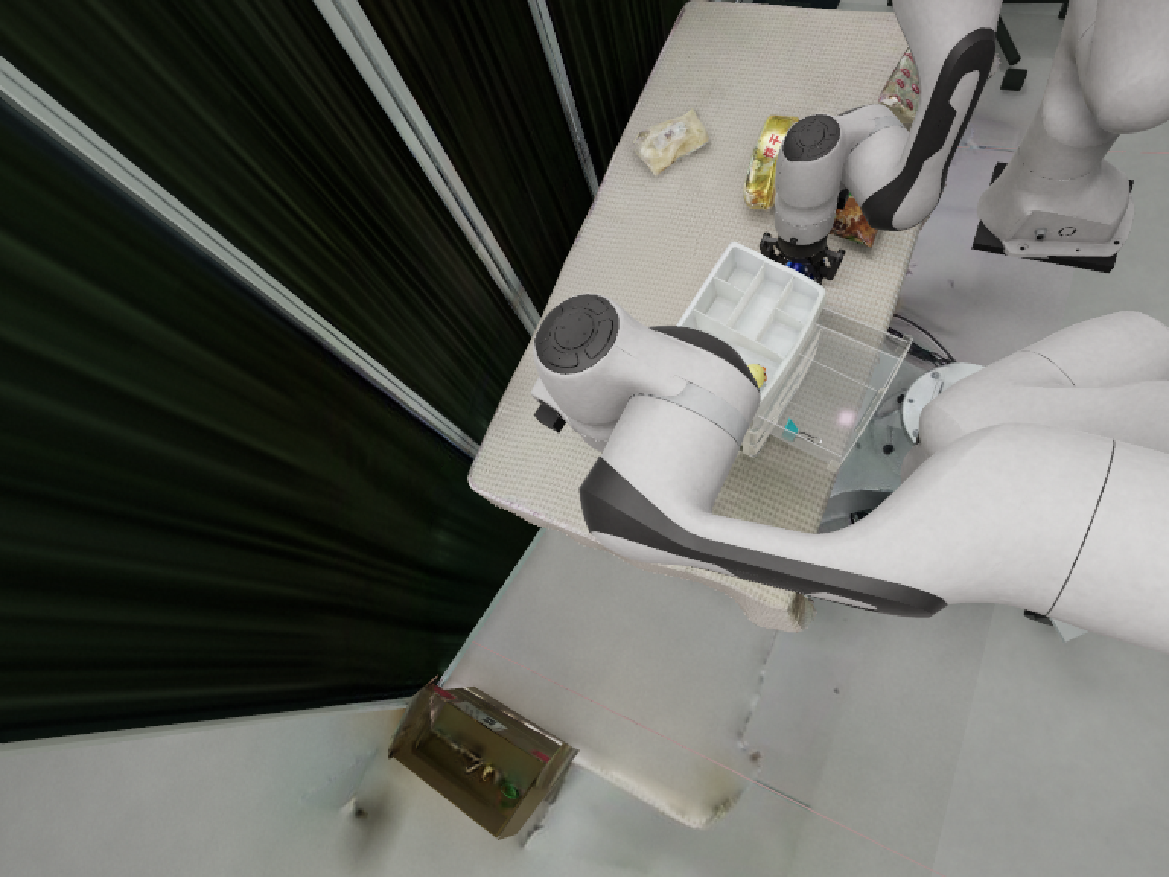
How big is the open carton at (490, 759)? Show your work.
Real span ≈ 38.7 cm
Endpoints: (410, 700), (543, 798)
Span in pixels = √((543 - 410)² + (798 - 700)²) = 165 px
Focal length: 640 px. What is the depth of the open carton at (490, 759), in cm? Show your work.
Distance from the camera = focal length × real span / span in pixels = 640 × 38.7 / 165 = 150.1 cm
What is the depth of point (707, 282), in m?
0.926
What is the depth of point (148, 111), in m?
0.619
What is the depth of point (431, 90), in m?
1.229
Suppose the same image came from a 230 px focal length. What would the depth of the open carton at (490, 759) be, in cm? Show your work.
Distance from the camera = focal length × real span / span in pixels = 230 × 38.7 / 165 = 53.9 cm
